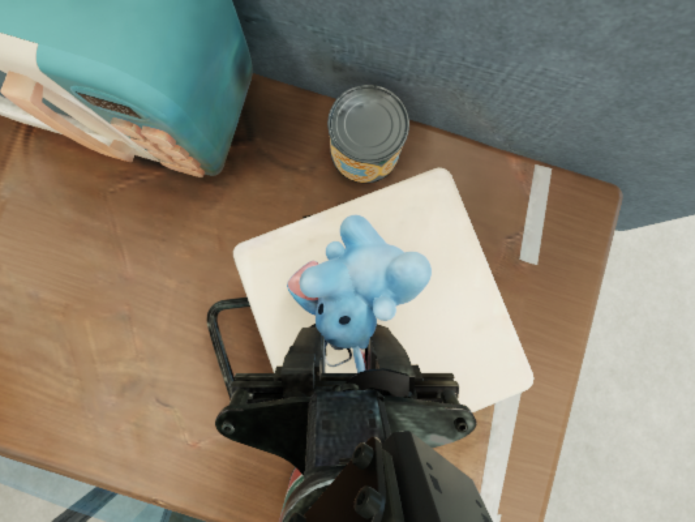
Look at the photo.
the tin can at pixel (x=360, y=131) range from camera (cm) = 28.7
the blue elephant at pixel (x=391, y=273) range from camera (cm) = 16.6
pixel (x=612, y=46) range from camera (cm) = 20.3
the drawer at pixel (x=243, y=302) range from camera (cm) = 28.1
